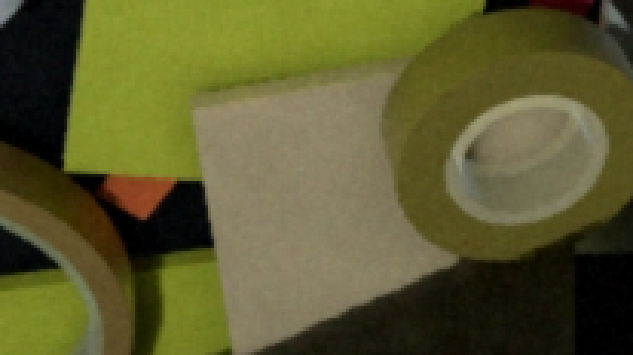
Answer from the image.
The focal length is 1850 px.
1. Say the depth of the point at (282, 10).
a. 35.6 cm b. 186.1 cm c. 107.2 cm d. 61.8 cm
a.
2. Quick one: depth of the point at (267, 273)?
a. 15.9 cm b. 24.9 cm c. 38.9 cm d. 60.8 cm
c.
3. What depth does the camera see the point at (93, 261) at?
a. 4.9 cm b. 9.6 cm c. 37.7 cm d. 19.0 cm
c.
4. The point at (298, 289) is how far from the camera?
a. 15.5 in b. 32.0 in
a.
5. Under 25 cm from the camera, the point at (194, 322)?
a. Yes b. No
b.
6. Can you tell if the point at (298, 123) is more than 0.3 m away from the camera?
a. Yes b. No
a.
